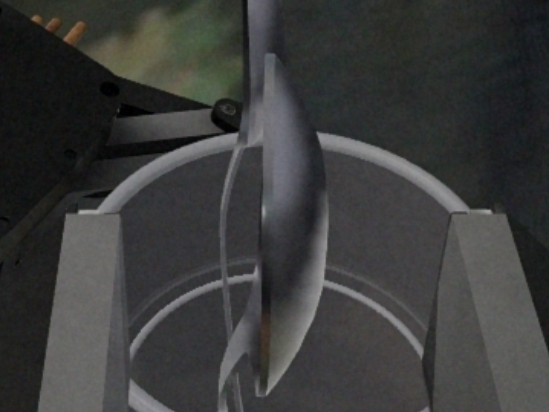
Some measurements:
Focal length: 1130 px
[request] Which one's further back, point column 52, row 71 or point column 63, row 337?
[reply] point column 52, row 71
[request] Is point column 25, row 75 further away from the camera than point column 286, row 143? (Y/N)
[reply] Y
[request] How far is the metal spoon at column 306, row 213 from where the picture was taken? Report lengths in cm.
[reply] 11.9
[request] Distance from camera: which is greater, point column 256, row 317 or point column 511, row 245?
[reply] point column 256, row 317
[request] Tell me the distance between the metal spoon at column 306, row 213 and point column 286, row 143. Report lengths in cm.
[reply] 0.9
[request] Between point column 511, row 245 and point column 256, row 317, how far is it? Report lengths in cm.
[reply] 4.7
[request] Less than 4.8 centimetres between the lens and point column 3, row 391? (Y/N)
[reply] N
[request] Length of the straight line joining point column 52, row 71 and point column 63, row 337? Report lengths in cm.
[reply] 15.6
